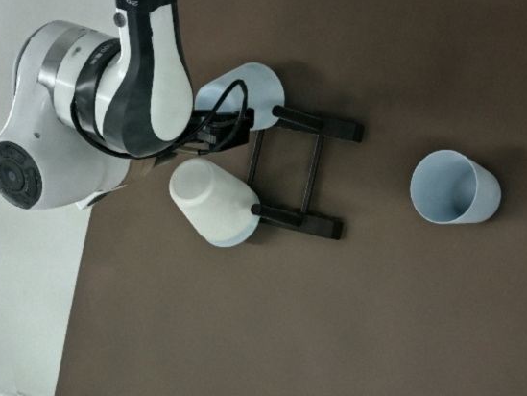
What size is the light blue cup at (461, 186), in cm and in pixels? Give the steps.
True size: about 9.6 cm
Opposite edges: (411, 186), (499, 186)
Size in the image = 499 - 411 = 88 px
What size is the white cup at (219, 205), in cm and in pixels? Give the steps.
True size: about 10.3 cm
Opposite edges: (179, 165), (243, 229)
Size in the image = sqrt((243 - 179)^2 + (229 - 165)^2) = 91 px
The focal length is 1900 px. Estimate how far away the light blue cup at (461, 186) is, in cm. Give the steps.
Depth = focal length * true size / size in the image = 1900 * 9.6 / 88 = 207.3 cm
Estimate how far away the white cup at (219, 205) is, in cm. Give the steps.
Depth = focal length * true size / size in the image = 1900 * 10.3 / 91 = 215.1 cm
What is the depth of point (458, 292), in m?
2.01
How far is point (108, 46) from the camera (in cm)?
178.2
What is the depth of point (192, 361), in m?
2.18
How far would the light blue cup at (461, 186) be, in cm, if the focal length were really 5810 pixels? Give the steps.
Depth = focal length * true size / size in the image = 5810 * 9.6 / 88 = 633.8 cm
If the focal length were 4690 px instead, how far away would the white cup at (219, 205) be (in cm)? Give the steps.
Depth = focal length * true size / size in the image = 4690 * 10.3 / 91 = 530.8 cm
